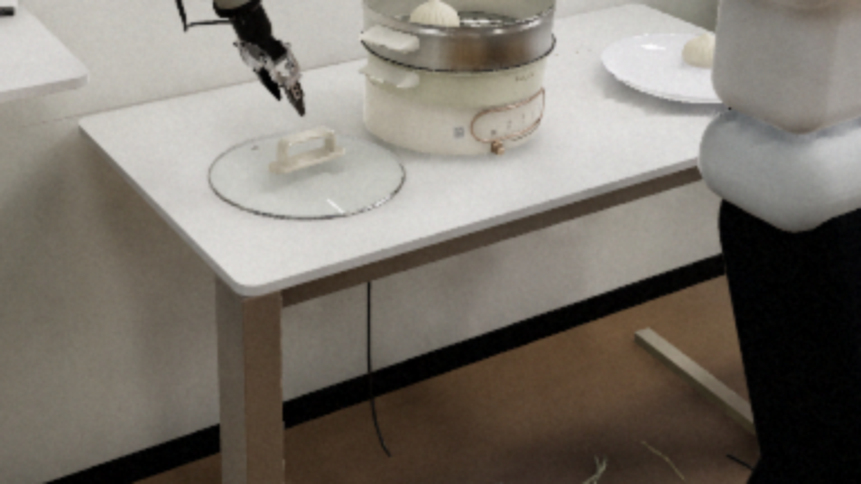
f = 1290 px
[INFO] the clear glass lid at 308,178 longest visible dimension: 0.9 feet
[INFO] the cream electric cooker at 463,92 distance from lens: 6.1 feet
